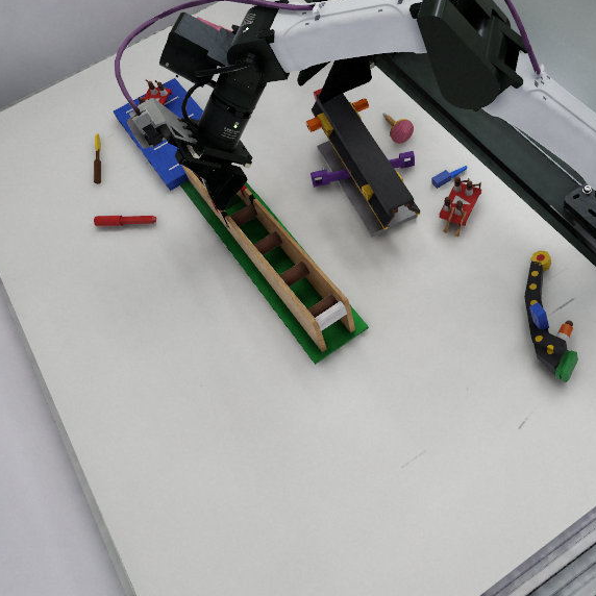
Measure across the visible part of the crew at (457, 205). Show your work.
Physical span: about 8.1 cm
Opposite edges: (444, 232), (470, 180)
Apparent span = sqrt((470 - 444)^2 + (232 - 180)^2) = 58 px
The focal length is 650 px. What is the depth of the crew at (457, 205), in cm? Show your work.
Distance = focal length * physical span / apparent span = 650 * 8.1 / 58 = 90.8 cm
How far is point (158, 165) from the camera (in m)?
1.053
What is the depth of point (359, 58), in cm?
89.2
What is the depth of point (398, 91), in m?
1.100
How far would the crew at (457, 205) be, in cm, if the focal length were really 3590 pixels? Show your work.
Distance = focal length * physical span / apparent span = 3590 * 8.1 / 58 = 501.4 cm
